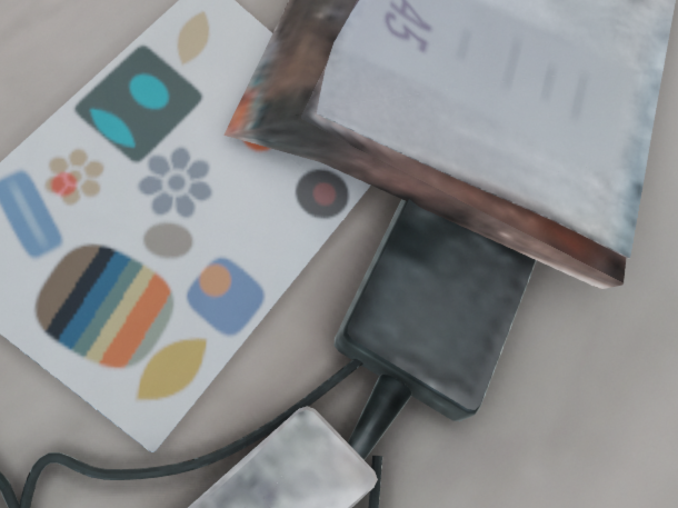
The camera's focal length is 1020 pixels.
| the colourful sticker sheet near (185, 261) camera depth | 49.3 cm |
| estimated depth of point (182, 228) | 49.7 cm |
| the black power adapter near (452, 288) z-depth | 48.6 cm |
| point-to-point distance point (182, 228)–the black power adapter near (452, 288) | 13.4 cm |
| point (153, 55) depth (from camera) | 52.1 cm |
